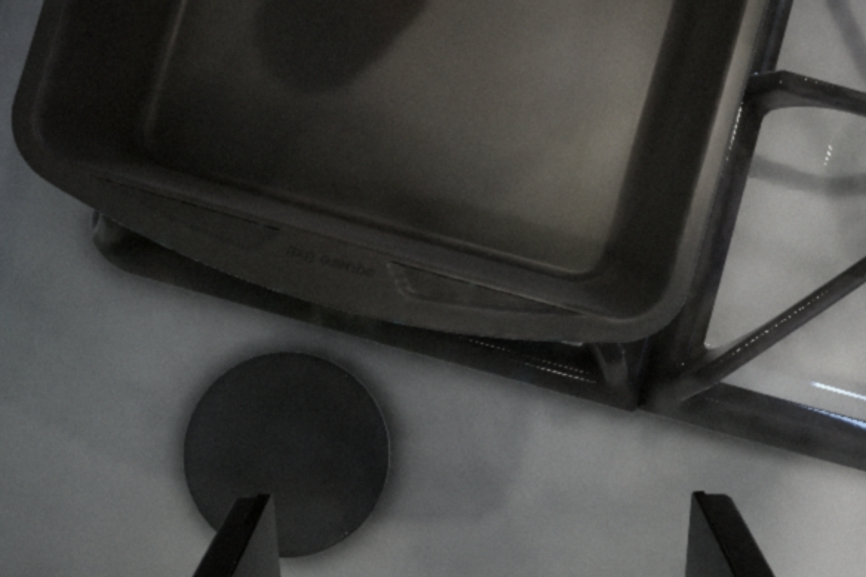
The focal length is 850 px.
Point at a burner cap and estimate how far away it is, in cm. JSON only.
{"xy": [235, 429], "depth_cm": 33.1}
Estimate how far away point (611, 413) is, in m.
0.341
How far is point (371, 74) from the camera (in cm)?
31.3
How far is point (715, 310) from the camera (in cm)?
37.2
